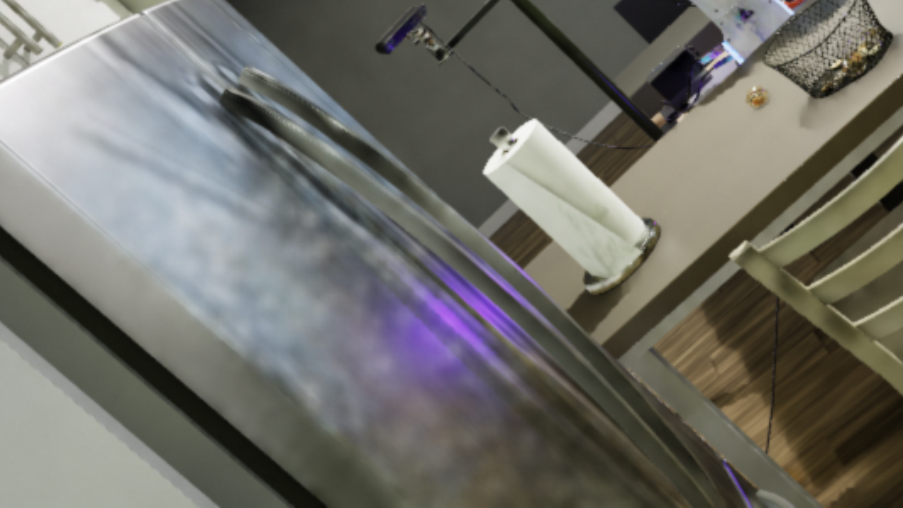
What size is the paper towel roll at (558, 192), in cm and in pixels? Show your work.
Physical size: about 29.4 cm
Edge pixels: (511, 148), (631, 262)
Size in the image = sqrt((631 - 511)^2 + (262 - 148)^2) = 166 px
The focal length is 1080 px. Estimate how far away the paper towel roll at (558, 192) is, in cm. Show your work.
Depth = focal length * physical size / size in the image = 1080 * 29.4 / 166 = 191.3 cm
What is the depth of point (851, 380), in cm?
282.5
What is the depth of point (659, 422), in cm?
136.1
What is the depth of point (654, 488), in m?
1.314
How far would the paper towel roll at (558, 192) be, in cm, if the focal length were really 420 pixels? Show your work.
Depth = focal length * physical size / size in the image = 420 * 29.4 / 166 = 74.4 cm
